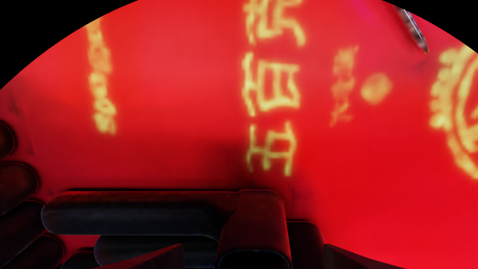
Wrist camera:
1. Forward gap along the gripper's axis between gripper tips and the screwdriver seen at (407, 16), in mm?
Around 6 millimetres
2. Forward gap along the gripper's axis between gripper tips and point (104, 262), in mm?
Around 26 millimetres
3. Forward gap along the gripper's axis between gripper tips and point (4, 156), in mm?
Around 24 millimetres
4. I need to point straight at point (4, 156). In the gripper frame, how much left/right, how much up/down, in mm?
Left: 136 millimetres, up: 42 millimetres
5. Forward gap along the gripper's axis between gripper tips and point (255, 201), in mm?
Around 20 millimetres
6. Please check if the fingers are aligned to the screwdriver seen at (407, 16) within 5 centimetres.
No
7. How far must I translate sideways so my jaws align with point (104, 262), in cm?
Left: 8.6 centimetres
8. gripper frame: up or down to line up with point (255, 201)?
Up
